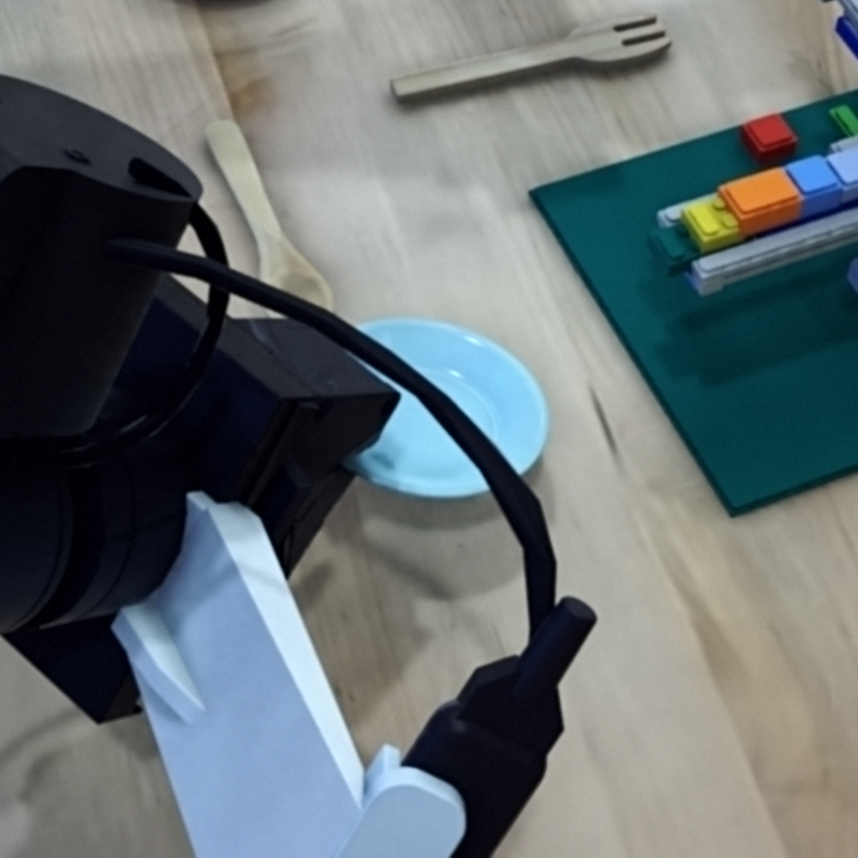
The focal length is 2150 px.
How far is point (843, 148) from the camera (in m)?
0.73
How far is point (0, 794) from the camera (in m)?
0.64
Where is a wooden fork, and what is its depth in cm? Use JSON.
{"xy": [580, 50], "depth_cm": 83.9}
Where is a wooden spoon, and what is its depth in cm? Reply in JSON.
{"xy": [271, 236], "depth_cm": 77.2}
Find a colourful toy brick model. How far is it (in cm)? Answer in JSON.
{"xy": [853, 248], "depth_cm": 78.6}
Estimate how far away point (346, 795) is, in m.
0.45
